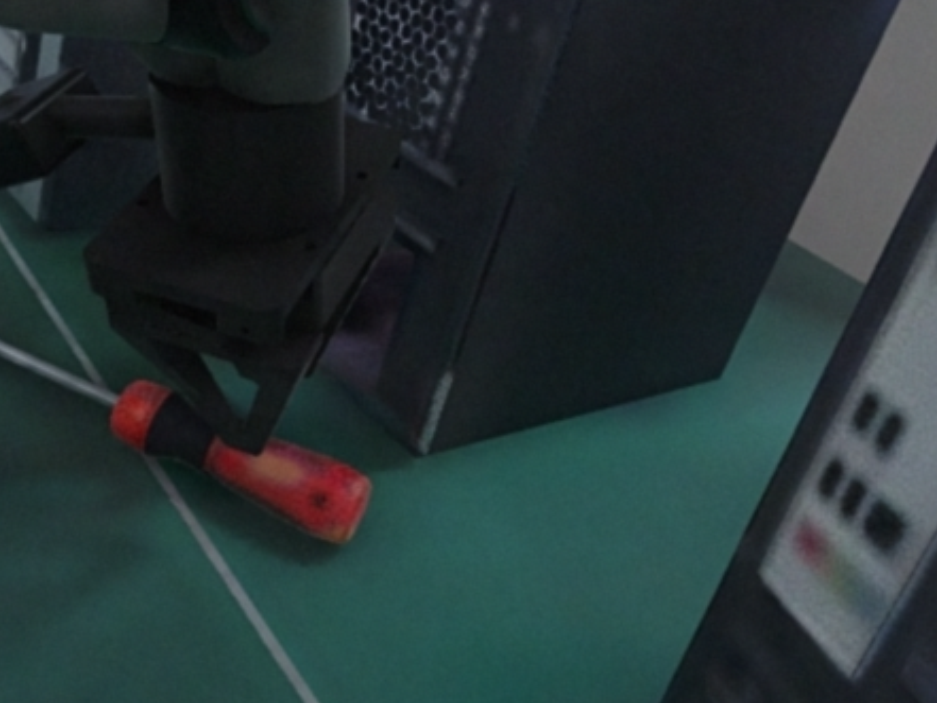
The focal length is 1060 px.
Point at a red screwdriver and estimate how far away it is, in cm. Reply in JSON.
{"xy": [160, 417], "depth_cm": 41.2}
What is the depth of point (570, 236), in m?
0.459
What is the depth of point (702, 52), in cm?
45.0
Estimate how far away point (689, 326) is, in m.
0.564
